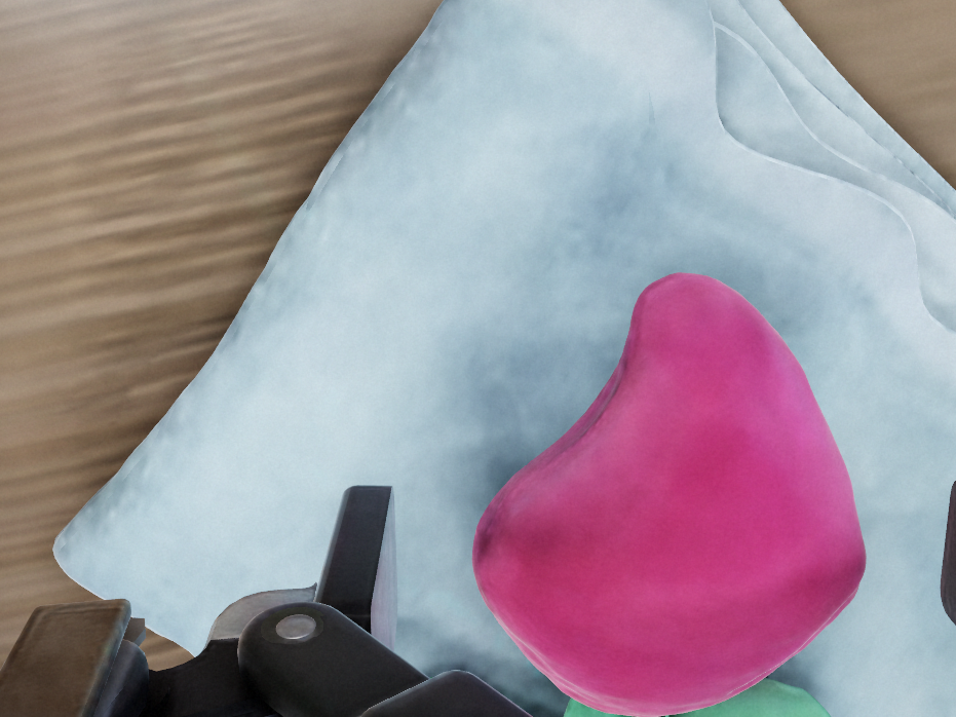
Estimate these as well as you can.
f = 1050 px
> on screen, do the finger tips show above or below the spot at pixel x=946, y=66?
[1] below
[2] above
1
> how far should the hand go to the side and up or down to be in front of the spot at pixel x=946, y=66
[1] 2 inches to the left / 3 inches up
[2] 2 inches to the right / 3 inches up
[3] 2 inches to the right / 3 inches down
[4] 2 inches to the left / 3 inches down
2
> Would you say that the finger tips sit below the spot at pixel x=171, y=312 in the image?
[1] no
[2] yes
2
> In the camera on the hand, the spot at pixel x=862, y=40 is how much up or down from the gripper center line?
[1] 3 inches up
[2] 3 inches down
1
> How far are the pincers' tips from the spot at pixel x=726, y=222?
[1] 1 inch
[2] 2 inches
2
